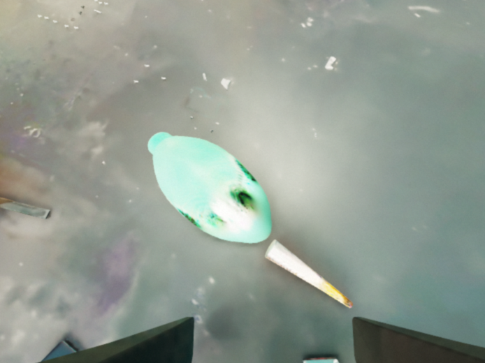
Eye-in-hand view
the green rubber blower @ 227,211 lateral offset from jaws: left: 23 millimeters
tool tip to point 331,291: 77 millimeters
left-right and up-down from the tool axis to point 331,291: right: 45 millimeters, down: 11 millimeters
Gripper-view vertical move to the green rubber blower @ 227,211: up
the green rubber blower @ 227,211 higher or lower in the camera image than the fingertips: higher
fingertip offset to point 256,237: left: 6 millimeters, up: 25 millimeters, forward: 55 millimeters
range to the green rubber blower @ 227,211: 108 millimeters
